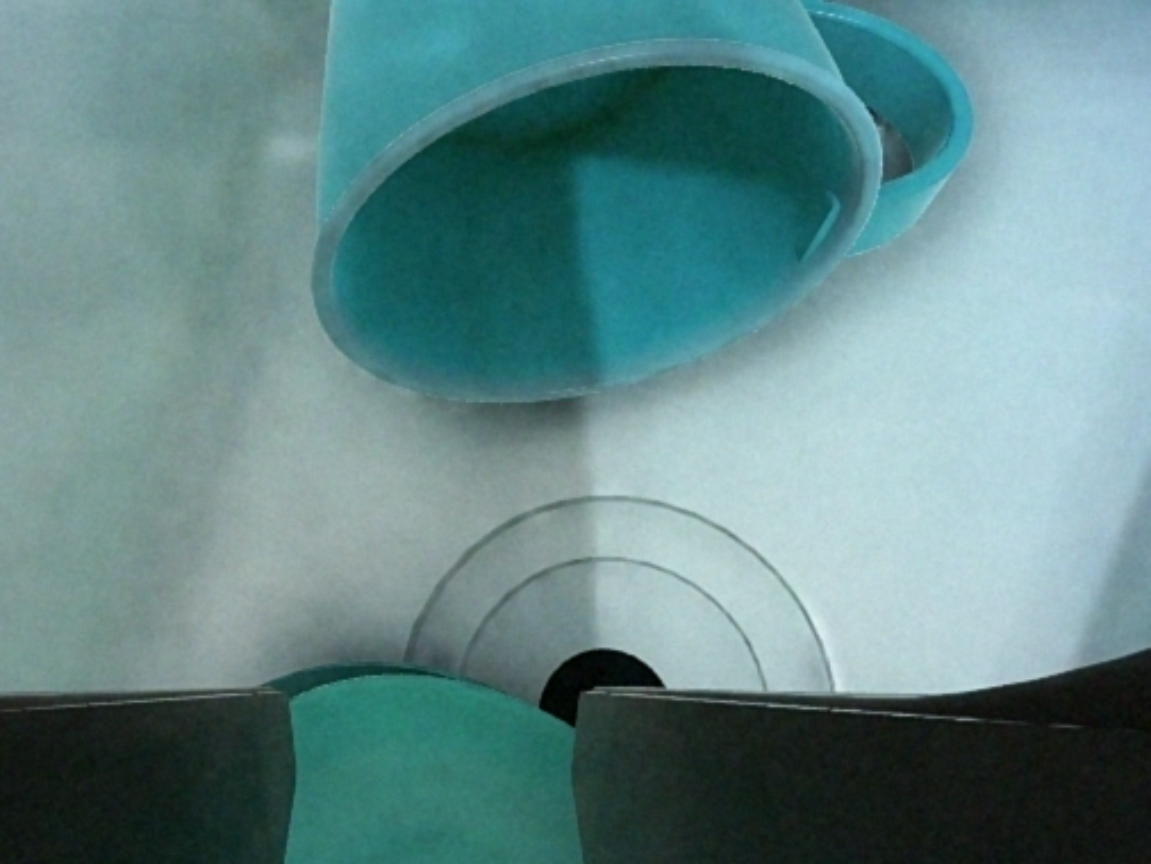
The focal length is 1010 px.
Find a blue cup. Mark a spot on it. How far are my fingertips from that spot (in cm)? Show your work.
Where the fingertips would meet: pixel (433, 729), depth ≈ 9.8 cm
Blue cup: pixel (558, 183), depth ≈ 13.7 cm
Ahead = object depth - fingertip depth = 13.7 - 9.8 = 3.9 cm
Right of the fingertips ≈ 1.7 cm
Down from the fingertips ≈ -6.7 cm
Distance = √(ahead² + right² + down²) = √(3.9² + 1.7² + (-6.7)²) = 7.9 cm
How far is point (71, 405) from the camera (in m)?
0.143
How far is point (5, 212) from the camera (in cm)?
12.6
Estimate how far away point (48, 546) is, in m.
0.147
